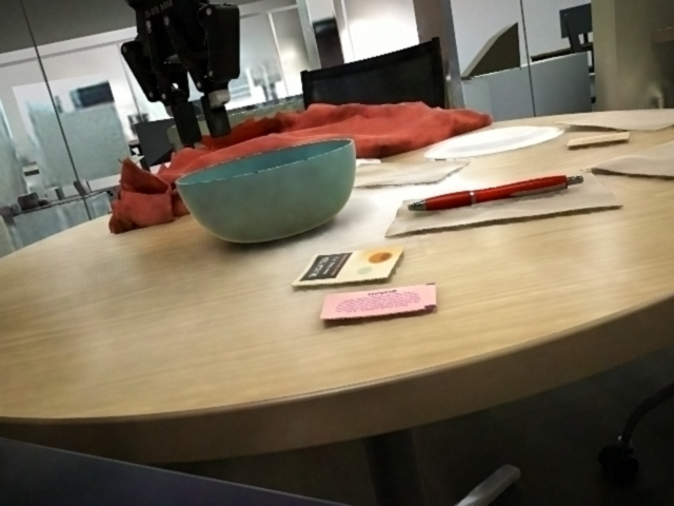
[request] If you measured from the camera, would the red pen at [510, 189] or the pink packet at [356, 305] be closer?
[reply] That's the pink packet.
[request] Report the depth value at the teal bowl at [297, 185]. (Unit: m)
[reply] Maybe 0.421 meters.
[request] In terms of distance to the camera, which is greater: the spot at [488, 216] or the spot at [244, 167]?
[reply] It's the spot at [244, 167].
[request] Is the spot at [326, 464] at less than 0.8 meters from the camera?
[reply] No.
